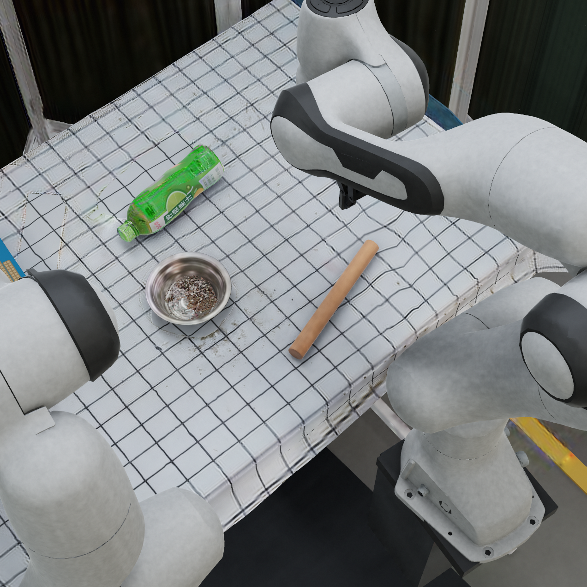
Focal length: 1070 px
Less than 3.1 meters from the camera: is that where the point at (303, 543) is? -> Yes
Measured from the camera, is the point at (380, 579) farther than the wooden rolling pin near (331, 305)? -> Yes
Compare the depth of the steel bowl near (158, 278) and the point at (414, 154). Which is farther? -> The steel bowl near (158, 278)
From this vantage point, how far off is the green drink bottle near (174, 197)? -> Approximately 1.76 meters
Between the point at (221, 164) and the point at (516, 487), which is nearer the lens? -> The point at (516, 487)
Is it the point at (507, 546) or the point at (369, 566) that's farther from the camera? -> The point at (369, 566)
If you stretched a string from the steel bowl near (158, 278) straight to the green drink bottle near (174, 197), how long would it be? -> Approximately 0.15 meters
